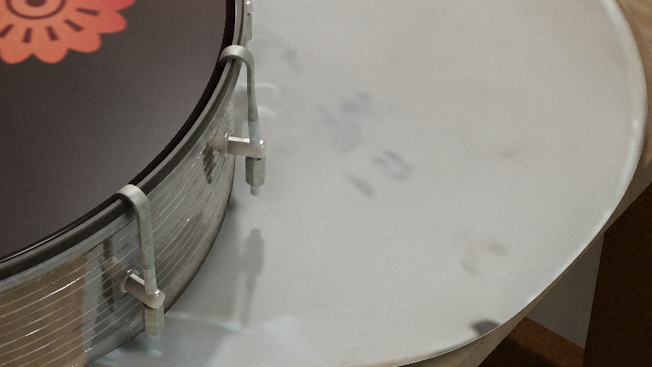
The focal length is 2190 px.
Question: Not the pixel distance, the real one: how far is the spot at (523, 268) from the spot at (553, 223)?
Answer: about 29 millimeters

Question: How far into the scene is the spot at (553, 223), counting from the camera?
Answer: about 901 millimeters

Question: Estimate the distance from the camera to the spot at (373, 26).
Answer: about 989 millimeters

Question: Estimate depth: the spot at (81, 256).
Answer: about 795 millimeters

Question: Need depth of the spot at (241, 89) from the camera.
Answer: about 957 millimeters

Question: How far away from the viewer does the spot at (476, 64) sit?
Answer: about 972 millimeters

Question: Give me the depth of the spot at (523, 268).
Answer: about 883 millimeters

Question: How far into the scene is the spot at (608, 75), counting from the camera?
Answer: about 963 millimeters

